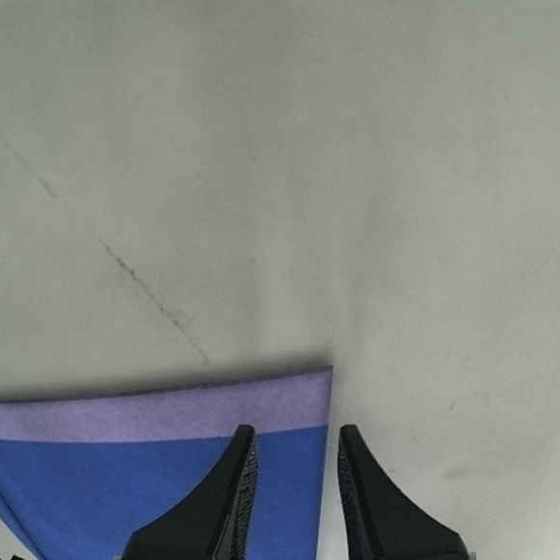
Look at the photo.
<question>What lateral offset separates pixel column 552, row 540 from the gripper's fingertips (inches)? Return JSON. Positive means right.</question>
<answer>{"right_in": 8.0}</answer>
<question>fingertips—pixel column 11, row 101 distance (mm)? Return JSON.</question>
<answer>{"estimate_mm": 188}</answer>
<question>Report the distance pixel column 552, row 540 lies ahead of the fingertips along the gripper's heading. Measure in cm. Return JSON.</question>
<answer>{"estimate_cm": 1.5}</answer>
